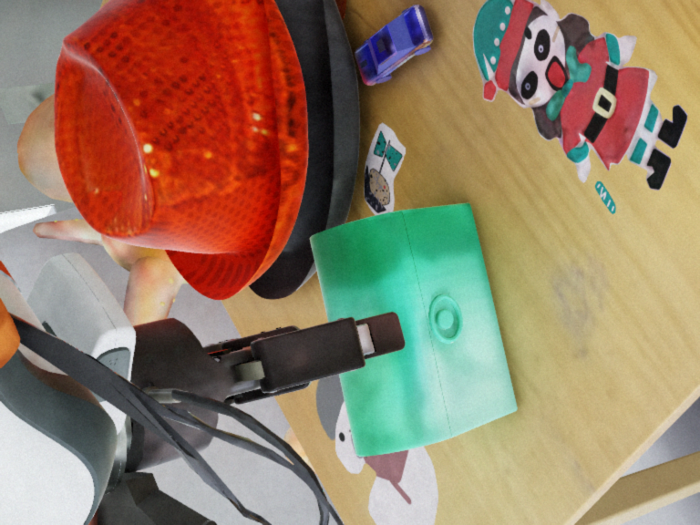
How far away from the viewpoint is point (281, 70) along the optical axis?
89.9 centimetres

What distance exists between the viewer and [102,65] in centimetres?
89.9

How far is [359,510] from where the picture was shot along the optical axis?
1025 mm

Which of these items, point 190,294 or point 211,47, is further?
point 190,294

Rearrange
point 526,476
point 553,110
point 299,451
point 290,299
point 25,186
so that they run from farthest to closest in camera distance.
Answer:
point 25,186 → point 299,451 → point 290,299 → point 526,476 → point 553,110

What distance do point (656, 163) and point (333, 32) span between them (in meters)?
0.26

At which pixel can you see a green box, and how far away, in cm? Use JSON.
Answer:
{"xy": [467, 373], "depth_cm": 84.7}

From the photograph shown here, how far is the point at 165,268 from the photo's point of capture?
1843mm

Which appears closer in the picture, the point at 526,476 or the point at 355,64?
the point at 526,476

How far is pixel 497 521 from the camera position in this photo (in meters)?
0.90

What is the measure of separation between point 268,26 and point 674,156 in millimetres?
286

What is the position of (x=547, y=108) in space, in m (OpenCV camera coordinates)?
(0.110, -0.086, 0.806)

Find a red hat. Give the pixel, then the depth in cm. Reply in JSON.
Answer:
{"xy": [205, 173], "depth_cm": 90.3}

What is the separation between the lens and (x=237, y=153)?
91.3 centimetres

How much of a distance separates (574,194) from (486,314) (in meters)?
0.10

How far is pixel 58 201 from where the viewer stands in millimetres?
2314

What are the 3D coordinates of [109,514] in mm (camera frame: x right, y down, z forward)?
(-126, 132, 758)

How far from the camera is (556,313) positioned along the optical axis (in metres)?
0.83

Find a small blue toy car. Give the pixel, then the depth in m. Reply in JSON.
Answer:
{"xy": [384, 46], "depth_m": 0.882}

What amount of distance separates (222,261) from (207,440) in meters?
0.28
